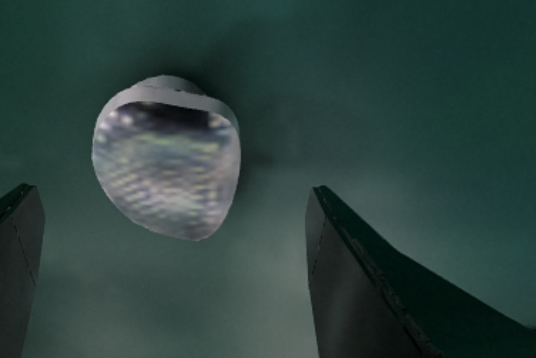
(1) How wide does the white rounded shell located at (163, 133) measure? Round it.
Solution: 3 centimetres
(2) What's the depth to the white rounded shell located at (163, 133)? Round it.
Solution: 13 centimetres
